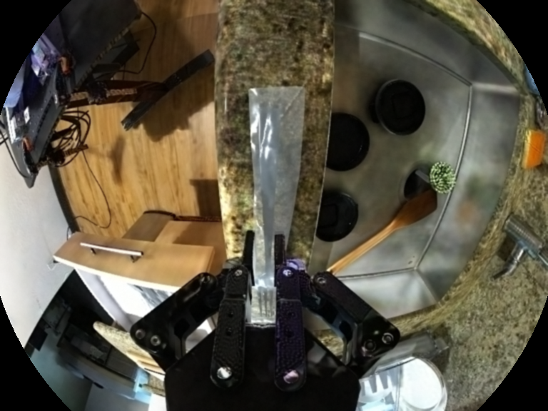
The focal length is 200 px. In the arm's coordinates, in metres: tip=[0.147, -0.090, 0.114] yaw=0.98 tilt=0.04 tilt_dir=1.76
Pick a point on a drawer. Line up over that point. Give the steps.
Drawer: pixel (127, 258)
Going straight down, the gripper lands at: (266, 215)
Error right in the image ~ -0.304 m
Error up in the image ~ -0.165 m
Image right, in the arm's axes = (cos(yaw), sin(yaw)) = (cos(0.98), sin(0.98)) = (0.557, 0.830)
Image up, in the arm's axes = (-sin(yaw), cos(yaw)) = (-0.830, 0.557)
Move = error right * image right + error up * image up = -0.304 * (0.557, 0.830) + (-0.165) * (-0.830, 0.557) = (-0.032, -0.344) m
Target = tip + move = (0.147, -0.090) + (-0.032, -0.344) = (0.115, -0.434) m
Distance to move = sqrt((-0.032)**2 + (-0.344)**2) = 0.345 m
Lined up to begin with (within 0.02 m)? 0.345 >= 0.02, so no
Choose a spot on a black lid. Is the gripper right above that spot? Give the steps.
Black lid: pixel (396, 105)
Going straight down, the gripper lands at: (266, 215)
Error right in the image ~ 0.217 m
Error up in the image ~ 0.118 m
Image right, in the arm's axes = (cos(yaw), sin(yaw)) = (cos(0.98), sin(0.98)) = (0.557, 0.830)
Image up, in the arm's axes = (-sin(yaw), cos(yaw)) = (-0.830, 0.557)
Move = error right * image right + error up * image up = 0.217 * (0.557, 0.830) + 0.118 * (-0.830, 0.557) = (0.023, 0.246) m
Target = tip + move = (0.147, -0.090) + (0.023, 0.246) = (0.170, 0.156) m
Distance to move = sqrt(0.023**2 + 0.246**2) = 0.247 m
Lined up (within 0.02 m)? 0.247 >= 0.02, so no
